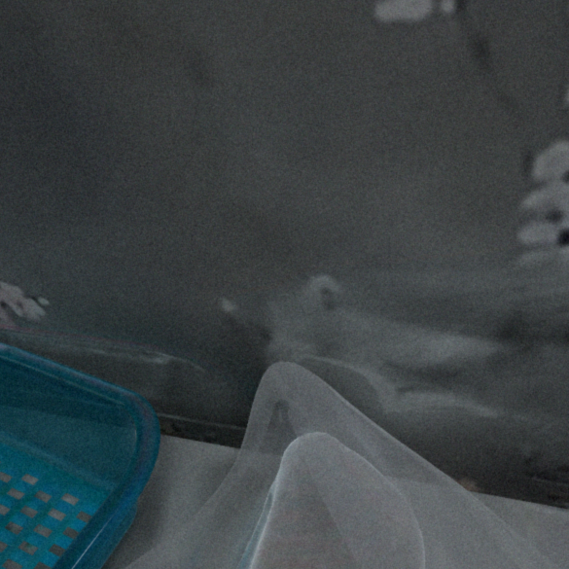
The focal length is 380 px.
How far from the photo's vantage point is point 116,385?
0.268m

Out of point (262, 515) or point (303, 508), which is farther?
point (262, 515)

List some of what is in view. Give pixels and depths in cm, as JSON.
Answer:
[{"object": "blue plastic basket", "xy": [38, 426], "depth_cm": 31.7}]

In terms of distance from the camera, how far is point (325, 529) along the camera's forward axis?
0.151 metres

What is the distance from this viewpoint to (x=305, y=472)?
0.169m

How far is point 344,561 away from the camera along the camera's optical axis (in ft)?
0.469

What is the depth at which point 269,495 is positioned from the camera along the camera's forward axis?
204 mm

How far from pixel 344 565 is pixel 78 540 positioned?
0.126 m

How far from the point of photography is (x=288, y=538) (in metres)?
0.159

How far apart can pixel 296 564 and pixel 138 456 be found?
11.0cm

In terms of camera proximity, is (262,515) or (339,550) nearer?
(339,550)

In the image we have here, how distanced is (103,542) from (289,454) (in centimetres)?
9.5

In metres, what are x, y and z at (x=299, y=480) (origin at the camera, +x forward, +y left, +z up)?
(0.170, -0.009, -0.084)

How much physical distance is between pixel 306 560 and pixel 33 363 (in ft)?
0.774

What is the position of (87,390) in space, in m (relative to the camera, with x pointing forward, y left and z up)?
(0.271, 0.119, -0.068)

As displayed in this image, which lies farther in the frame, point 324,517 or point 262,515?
point 262,515

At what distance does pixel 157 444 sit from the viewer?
0.232m

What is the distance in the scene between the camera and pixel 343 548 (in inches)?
5.74
